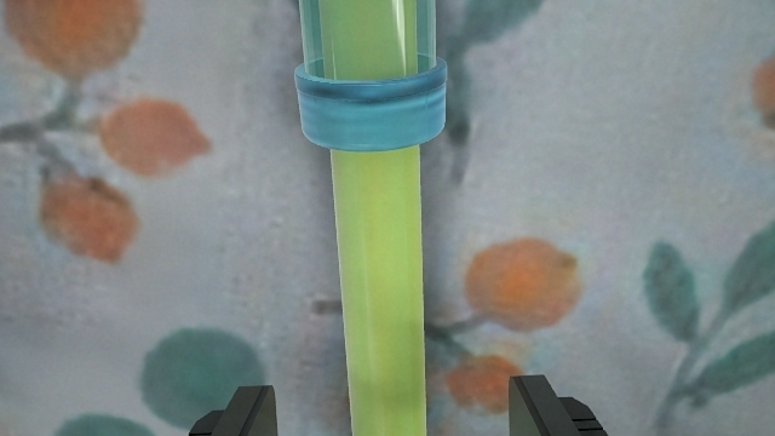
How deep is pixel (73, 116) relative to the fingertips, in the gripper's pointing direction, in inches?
Only counting the approach direction, pixel (73, 116) is forward of the fingertip plane by 1 in.
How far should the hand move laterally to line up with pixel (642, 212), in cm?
The arm's lateral step to align the jaws with pixel (642, 212) is 6 cm to the right.
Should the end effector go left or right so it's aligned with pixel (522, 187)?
Pixel (522, 187) is positioned to the gripper's right.
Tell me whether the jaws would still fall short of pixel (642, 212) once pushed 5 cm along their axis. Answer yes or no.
No.
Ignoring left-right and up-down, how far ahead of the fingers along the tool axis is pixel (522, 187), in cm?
The gripper's remaining advance to be level with pixel (522, 187) is 3 cm.
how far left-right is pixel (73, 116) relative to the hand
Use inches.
The horizontal offset in the image from the tool tip to pixel (73, 116) is 3 in to the left.
